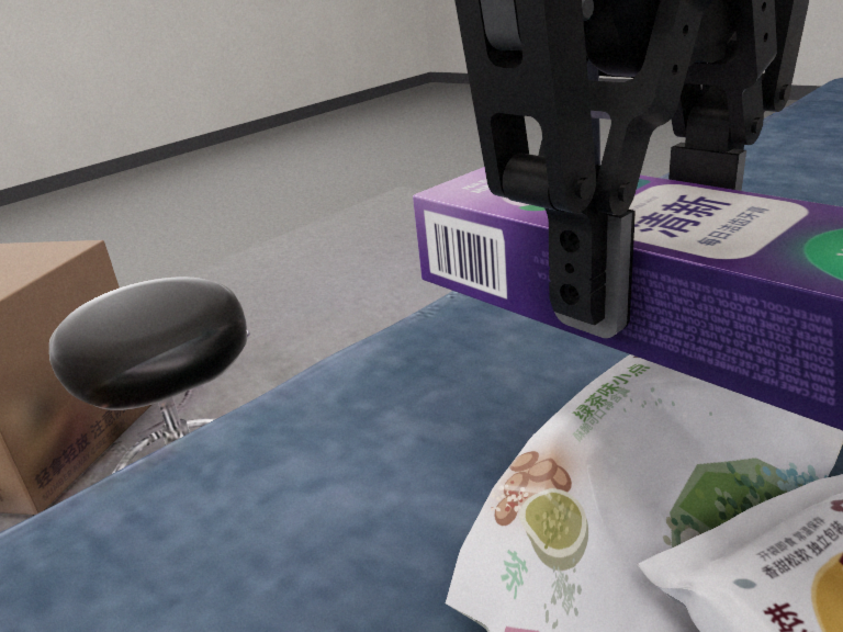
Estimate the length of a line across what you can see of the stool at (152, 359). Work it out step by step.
Physical span ≈ 28.8 cm
Endpoints: (78, 399), (243, 312)
Span in the image = sqrt((243 - 78)^2 + (399 - 312)^2) = 187 px
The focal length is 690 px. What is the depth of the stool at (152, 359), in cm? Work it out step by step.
Distance = focal length * physical span / span in the image = 690 * 28.8 / 187 = 106.3 cm
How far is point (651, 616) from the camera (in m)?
0.21
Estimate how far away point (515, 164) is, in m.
0.17
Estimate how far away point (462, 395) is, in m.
0.35
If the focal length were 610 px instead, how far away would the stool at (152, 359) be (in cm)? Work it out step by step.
Distance = focal length * physical span / span in the image = 610 * 28.8 / 187 = 93.9 cm
